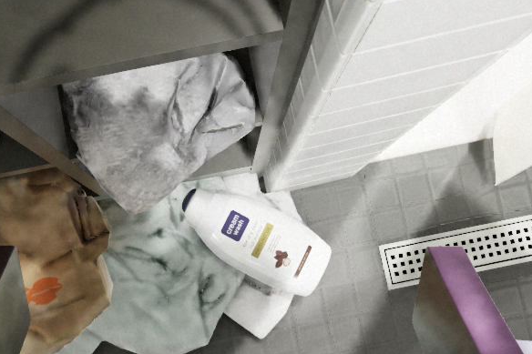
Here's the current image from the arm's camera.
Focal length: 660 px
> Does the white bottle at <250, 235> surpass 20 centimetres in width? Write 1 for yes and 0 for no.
0
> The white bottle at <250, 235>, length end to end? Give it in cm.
Around 22.9 centimetres, longest side.
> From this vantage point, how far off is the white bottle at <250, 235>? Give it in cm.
Close to 95.0 centimetres.
